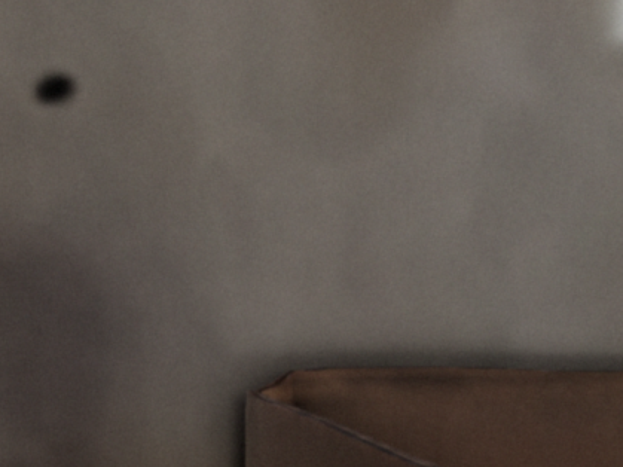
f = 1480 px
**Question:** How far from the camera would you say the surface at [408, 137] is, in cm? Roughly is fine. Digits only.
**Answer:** 13

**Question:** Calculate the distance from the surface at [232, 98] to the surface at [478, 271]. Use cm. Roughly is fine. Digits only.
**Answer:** 3

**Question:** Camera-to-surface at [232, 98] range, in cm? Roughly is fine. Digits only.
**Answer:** 13

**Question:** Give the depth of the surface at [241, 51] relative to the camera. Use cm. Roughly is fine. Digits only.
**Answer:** 13

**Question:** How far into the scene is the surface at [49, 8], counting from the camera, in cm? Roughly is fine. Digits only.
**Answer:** 12

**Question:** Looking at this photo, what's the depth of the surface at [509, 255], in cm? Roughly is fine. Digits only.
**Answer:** 14

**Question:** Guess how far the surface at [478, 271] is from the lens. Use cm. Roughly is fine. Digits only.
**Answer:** 14

